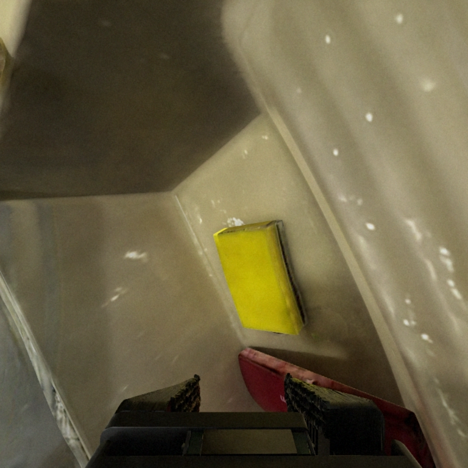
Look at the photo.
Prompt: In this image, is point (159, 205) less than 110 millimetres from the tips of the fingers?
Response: no

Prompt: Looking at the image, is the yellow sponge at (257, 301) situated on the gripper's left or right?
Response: right

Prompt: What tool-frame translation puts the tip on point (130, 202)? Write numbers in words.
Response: left: one hundred twenty-three millimetres, up: one hundred twenty-five millimetres, forward: one hundred fifty-seven millimetres

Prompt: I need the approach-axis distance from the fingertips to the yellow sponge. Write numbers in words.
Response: one hundred thirty-seven millimetres

